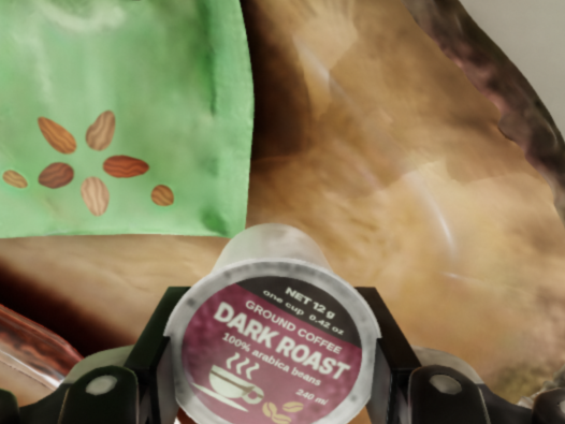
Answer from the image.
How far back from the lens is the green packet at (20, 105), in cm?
I'd say 11.7 centimeters.
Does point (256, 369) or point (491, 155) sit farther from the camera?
Point (491, 155), by depth.
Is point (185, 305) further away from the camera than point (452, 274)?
no
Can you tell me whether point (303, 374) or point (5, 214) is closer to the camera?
Point (303, 374) is closest.
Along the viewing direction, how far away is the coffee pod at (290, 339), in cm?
Maybe 8.3 centimeters.
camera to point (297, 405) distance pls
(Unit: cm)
8.8 centimeters or so.
